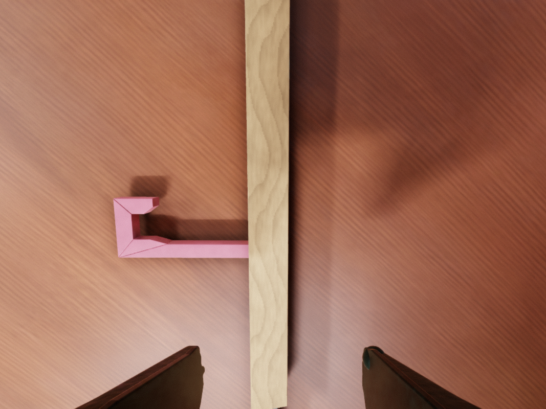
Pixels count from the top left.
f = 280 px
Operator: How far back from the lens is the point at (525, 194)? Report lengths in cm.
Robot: 11.7
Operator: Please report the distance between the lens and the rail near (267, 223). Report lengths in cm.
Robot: 10.9
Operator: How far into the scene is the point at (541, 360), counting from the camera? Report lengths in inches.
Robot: 5.0
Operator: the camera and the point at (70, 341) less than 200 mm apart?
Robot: Yes
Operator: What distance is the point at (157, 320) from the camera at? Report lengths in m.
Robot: 0.134
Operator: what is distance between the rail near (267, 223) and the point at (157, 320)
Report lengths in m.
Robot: 0.075
